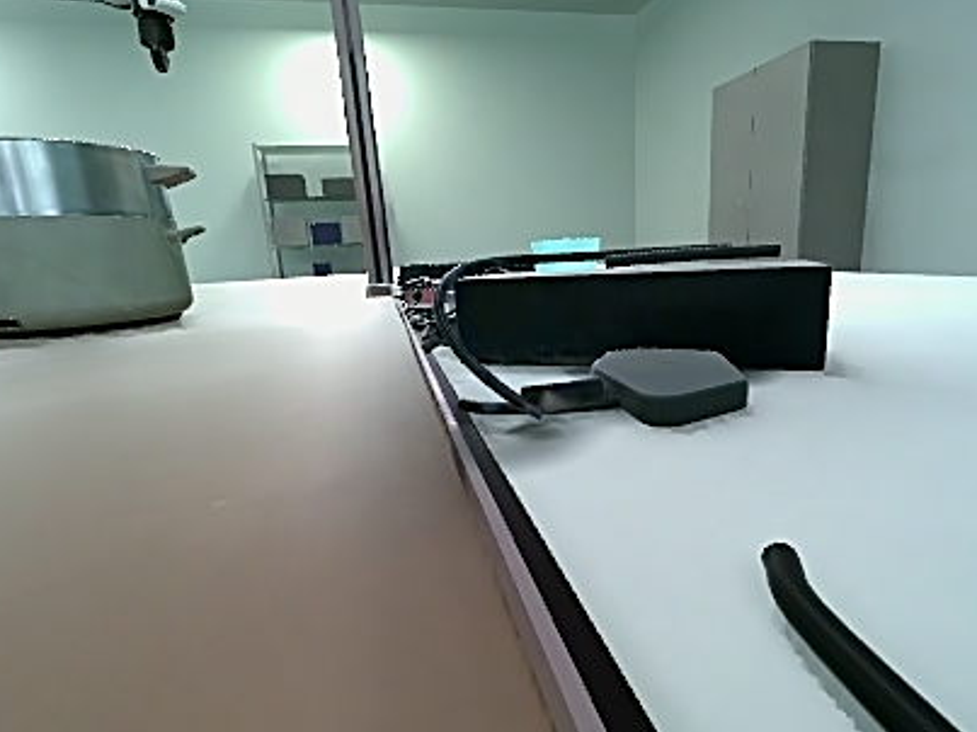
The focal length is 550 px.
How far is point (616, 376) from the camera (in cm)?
24.5
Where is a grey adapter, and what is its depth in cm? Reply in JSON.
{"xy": [646, 376], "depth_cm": 24.2}
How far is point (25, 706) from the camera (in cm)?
9.6
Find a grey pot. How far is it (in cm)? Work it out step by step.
Location: (86, 277)
Edge pixels: (54, 216), (54, 336)
Apparent size = 336 - 216 = 120 px
Actual size ~ 13.4 cm
Depth = focal length * actual size / apparent size = 550 * 13.4 / 120 = 61.4 cm
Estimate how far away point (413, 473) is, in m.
0.189
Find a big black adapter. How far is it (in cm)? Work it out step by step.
Location: (665, 316)
Edge pixels: (453, 315), (829, 315)
Apparent size = 829 - 453 = 376 px
Actual size ~ 20.8 cm
Depth = focal length * actual size / apparent size = 550 * 20.8 / 376 = 30.4 cm
